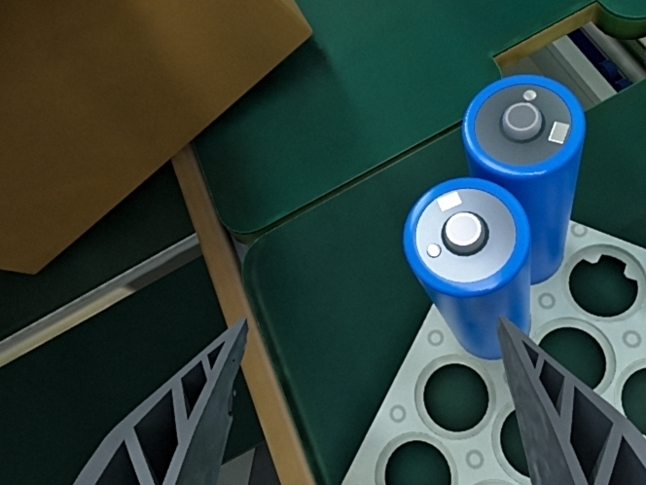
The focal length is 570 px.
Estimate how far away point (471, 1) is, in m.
0.399
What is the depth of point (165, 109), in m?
0.367
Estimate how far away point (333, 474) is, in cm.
29.9
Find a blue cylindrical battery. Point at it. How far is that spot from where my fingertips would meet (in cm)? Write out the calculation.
Where the fingertips would meet: pixel (372, 322), depth ≈ 14.2 cm
Blue cylindrical battery: pixel (477, 278), depth ≈ 17.2 cm
Ahead = object depth − fingertip depth = 17.2 − 14.2 = 3.0 cm
Right of the fingertips ≈ 3.2 cm
Down from the fingertips ≈ -0.7 cm
Distance = √(ahead² + right² + down²) = √(3.0² + 3.2² + (-0.7)²) = 4.4 cm
